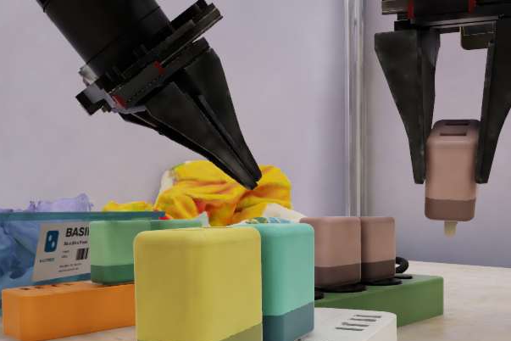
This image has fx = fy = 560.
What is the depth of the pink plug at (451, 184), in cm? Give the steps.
True span ≈ 6.6 cm
Opposite edges: (450, 237), (453, 119)
Apparent span = √((453 − 450)² + (237 − 119)²) = 118 px
Depth = focal length × true span / apparent span = 560 × 6.6 / 118 = 31.3 cm
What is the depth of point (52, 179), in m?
0.773
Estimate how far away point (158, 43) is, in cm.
31.7
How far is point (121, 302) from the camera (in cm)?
40.7
